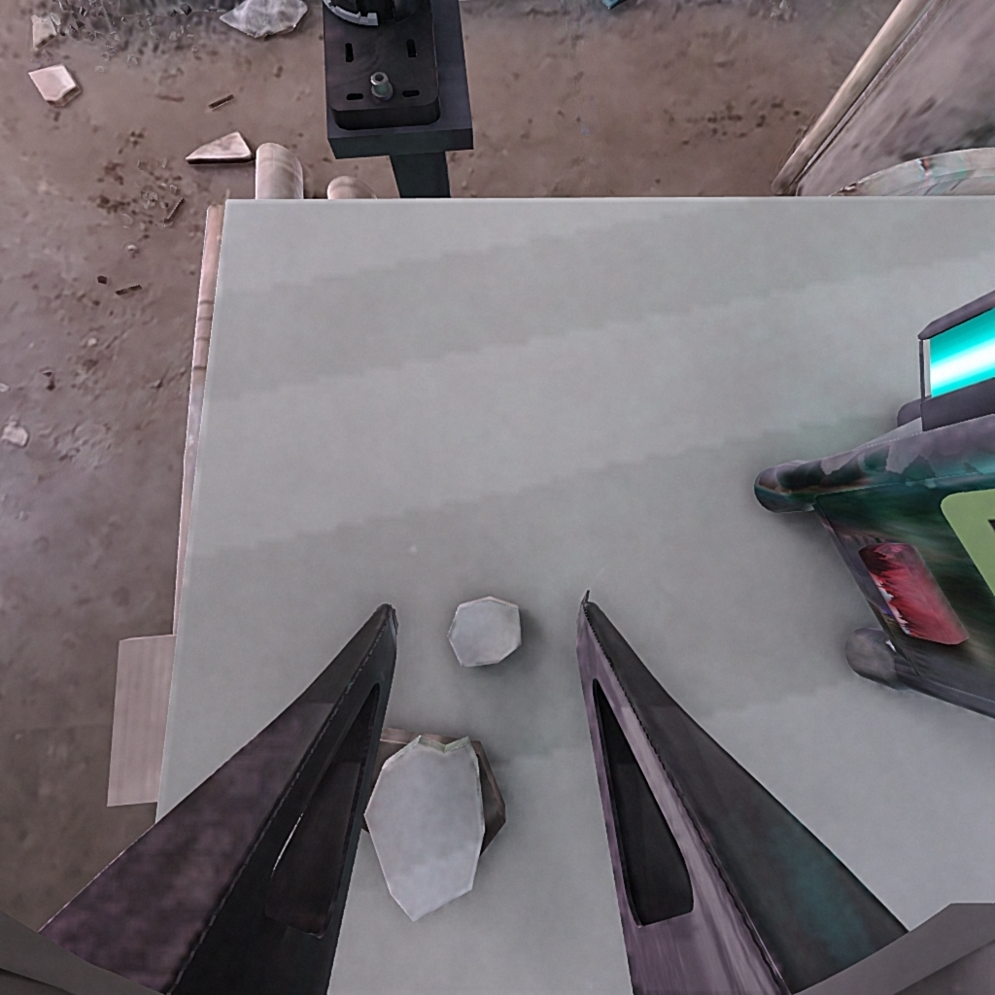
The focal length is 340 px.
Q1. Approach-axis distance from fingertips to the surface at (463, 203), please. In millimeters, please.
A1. 122 mm

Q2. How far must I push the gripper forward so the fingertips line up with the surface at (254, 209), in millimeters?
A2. 119 mm

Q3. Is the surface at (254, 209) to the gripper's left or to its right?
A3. left

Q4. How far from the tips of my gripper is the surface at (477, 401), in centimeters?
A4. 7.7 cm

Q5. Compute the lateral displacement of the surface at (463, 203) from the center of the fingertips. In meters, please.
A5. left: 0.012 m

